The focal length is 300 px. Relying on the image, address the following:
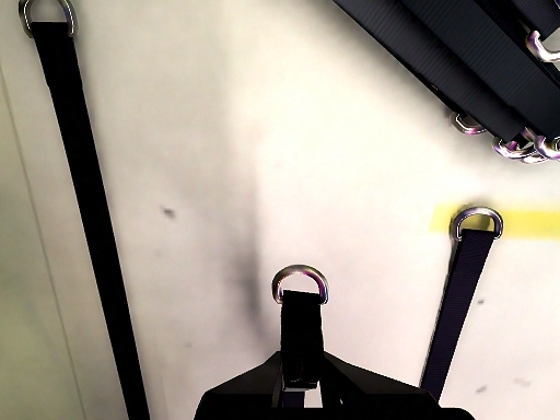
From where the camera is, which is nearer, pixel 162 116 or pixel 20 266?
pixel 162 116

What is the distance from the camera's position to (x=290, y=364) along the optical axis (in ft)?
0.423

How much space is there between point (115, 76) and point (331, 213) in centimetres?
12.8

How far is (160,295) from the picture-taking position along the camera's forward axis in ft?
0.626

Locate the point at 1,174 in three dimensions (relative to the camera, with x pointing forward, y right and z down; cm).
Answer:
(16.2, -14.9, -1.9)

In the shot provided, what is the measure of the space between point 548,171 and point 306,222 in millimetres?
130

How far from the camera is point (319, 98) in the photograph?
147 millimetres

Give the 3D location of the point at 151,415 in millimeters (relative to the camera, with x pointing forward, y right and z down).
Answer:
(233, -99, 158)

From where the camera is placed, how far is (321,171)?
0.160 meters

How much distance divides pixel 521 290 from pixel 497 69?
0.140m

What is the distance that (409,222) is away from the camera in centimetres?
17.1

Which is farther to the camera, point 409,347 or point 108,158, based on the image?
point 409,347

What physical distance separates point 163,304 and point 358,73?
17.5 centimetres

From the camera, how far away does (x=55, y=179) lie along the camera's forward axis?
163 millimetres

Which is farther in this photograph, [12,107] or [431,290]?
[431,290]

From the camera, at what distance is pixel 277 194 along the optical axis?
6.49 inches

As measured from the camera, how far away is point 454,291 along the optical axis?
0.605 feet
